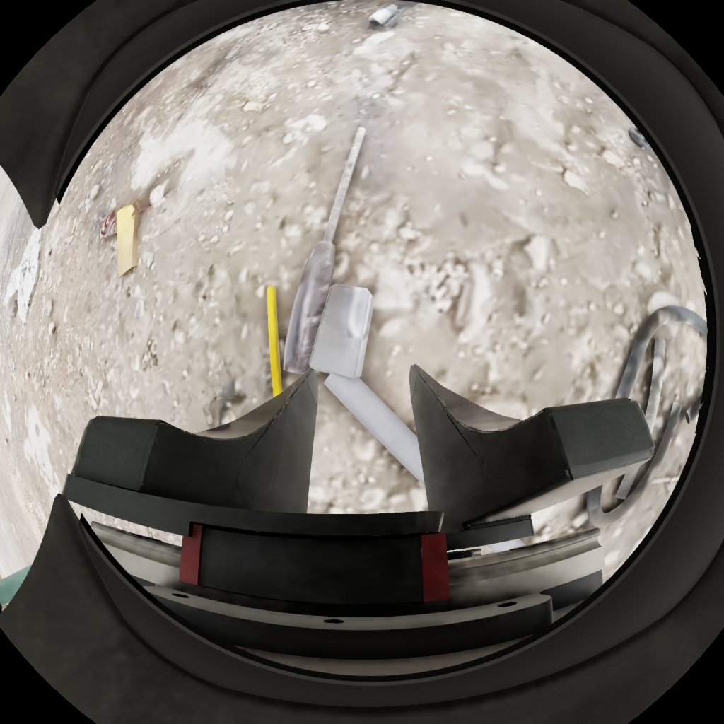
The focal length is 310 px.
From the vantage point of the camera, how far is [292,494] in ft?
0.336

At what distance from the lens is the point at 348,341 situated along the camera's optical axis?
23.0 cm

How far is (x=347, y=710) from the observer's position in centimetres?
0.9

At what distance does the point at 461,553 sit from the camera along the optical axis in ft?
0.191

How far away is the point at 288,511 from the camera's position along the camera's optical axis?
9.7cm

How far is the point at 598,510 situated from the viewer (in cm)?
20.1

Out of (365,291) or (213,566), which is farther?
(365,291)

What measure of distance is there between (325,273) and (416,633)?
0.798ft

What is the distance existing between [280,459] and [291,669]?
0.087 m

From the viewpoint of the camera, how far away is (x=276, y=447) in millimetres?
89

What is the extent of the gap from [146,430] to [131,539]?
0.059 feet

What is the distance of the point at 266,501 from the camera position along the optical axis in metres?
0.078

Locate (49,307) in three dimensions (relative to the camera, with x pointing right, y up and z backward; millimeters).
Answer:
(-599, 105, -370)

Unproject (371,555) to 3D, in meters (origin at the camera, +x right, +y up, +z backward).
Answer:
(0.001, -0.021, -0.029)

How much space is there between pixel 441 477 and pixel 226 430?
6.8 cm

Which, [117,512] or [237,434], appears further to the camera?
[237,434]

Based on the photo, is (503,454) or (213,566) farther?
(503,454)
